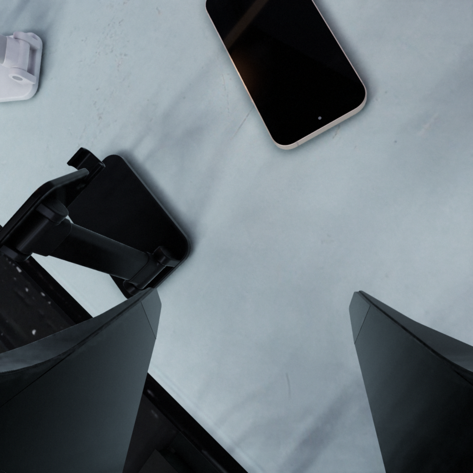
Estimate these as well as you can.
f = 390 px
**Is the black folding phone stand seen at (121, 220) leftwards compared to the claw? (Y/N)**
Y

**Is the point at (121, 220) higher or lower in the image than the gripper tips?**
Higher

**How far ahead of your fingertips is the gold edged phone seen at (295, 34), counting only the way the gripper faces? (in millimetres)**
218 mm

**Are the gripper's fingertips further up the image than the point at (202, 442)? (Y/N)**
Y

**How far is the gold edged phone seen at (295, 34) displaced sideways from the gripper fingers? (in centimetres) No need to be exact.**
3 cm to the right

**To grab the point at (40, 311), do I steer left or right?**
Left

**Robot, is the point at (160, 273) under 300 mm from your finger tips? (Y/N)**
Y

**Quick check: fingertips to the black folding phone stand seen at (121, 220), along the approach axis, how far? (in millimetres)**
139 mm

